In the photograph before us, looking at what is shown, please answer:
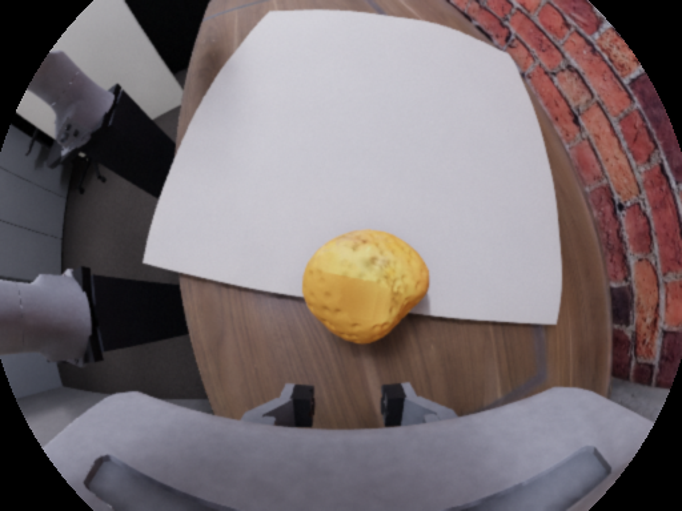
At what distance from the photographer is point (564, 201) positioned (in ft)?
1.01

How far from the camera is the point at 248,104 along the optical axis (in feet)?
1.01

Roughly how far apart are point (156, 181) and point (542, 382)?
109.9 cm

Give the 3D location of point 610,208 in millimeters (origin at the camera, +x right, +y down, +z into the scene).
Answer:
(522, -92, 259)

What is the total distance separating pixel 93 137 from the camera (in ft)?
1.05

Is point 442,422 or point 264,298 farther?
point 264,298

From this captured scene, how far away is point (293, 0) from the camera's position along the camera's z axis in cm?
39.6

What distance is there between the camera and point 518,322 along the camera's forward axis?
0.26m

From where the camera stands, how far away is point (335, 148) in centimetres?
29.8

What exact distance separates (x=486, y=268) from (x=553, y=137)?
0.37 m

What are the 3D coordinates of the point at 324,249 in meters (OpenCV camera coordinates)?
(-0.014, -0.005, 0.202)

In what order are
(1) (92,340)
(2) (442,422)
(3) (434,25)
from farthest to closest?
(3) (434,25)
(1) (92,340)
(2) (442,422)

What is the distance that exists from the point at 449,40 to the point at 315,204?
489mm

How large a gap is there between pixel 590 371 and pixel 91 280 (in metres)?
0.96

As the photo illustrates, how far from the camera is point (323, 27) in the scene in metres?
0.35

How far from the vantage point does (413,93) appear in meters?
0.32

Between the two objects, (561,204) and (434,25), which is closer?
(561,204)
